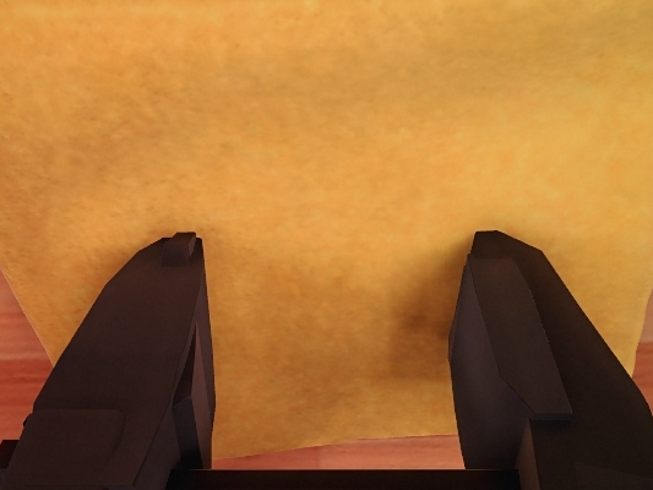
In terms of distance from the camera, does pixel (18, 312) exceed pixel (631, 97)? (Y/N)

Y

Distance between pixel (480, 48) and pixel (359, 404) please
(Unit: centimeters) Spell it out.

Eight centimetres

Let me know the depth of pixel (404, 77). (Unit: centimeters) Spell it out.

Nine centimetres

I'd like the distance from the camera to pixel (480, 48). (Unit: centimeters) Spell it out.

Nine centimetres

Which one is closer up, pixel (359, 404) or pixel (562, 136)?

Pixel (562, 136)

